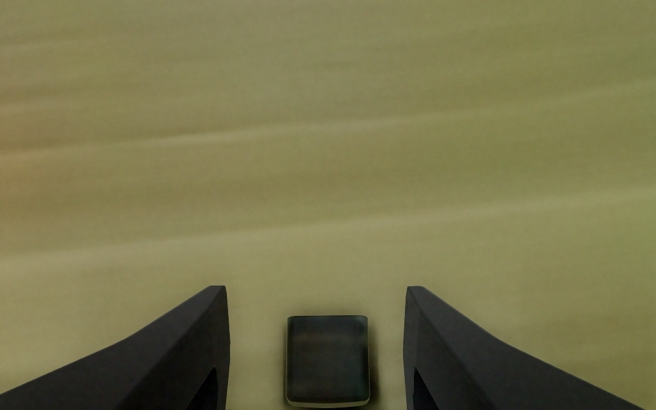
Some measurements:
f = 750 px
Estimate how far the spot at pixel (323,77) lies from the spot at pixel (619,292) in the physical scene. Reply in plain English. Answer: approx 8.5 cm
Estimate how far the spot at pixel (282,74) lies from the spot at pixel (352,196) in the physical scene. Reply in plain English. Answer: approx 3.8 cm
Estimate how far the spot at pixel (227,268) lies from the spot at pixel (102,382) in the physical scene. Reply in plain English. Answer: approx 9.2 cm
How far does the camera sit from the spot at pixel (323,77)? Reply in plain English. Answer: The camera is 18.6 cm from the spot at pixel (323,77).
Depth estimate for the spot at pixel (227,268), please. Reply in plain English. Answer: It's roughly 16.6 cm from the lens.
